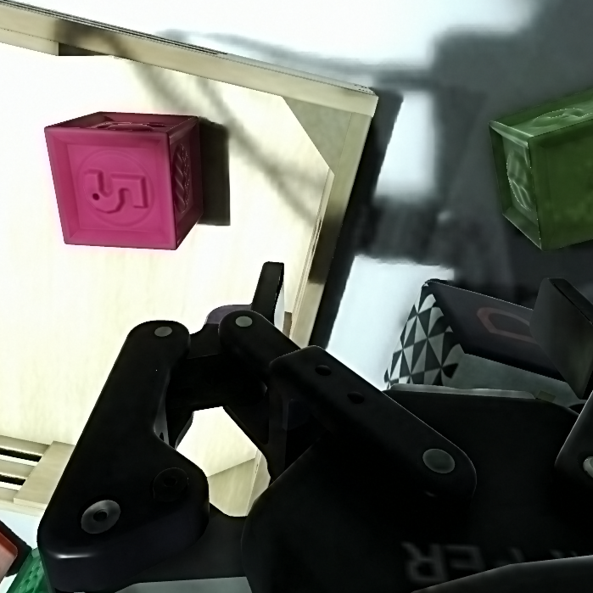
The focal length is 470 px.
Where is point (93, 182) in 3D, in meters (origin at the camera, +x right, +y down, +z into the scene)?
(-0.090, -0.051, 0.204)

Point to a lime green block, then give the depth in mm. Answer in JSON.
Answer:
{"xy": [567, 187], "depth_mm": 201}

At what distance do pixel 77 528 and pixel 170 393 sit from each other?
1.81 inches

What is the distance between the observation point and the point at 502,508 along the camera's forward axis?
0.08 meters

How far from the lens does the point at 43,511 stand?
31.5 centimetres

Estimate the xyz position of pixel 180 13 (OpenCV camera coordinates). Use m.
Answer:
(-0.057, -0.139, 0.219)

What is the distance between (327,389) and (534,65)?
218mm

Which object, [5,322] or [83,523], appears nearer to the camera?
[83,523]

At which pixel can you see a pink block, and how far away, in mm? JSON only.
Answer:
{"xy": [153, 160], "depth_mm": 201}

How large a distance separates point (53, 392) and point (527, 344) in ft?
0.99

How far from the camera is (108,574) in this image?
67 millimetres

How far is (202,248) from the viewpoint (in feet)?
0.90

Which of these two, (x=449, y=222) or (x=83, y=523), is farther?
(x=449, y=222)

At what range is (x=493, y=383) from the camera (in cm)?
21.7

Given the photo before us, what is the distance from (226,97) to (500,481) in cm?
21.3

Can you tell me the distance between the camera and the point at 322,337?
0.30 m

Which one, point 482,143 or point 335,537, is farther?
point 482,143

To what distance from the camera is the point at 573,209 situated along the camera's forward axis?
206 millimetres

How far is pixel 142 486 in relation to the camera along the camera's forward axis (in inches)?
2.88
